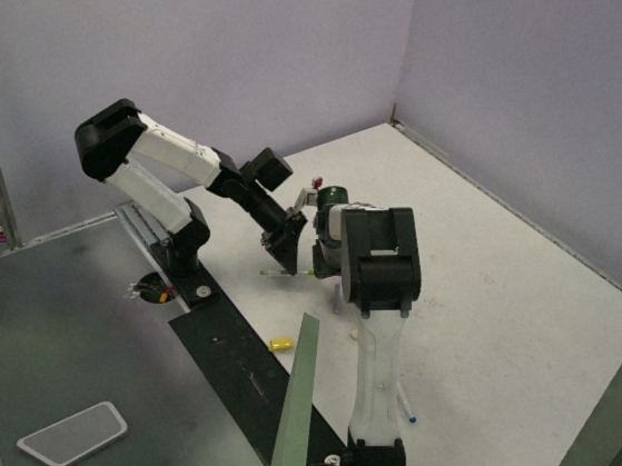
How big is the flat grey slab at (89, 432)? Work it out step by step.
Actual span ≈ 15.7 cm
Opposite edges: (33, 458), (122, 418)
Span in the image = √((122 - 33)² + (458 - 418)²) = 98 px
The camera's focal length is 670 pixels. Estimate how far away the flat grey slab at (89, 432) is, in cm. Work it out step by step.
Depth = focal length × actual span / span in the image = 670 × 15.7 / 98 = 107.3 cm
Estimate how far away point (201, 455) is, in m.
1.112
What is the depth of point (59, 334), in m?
1.311
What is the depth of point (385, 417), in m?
0.909
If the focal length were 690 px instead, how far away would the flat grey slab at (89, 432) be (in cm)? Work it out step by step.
Depth = focal length × actual span / span in the image = 690 × 15.7 / 98 = 110.5 cm
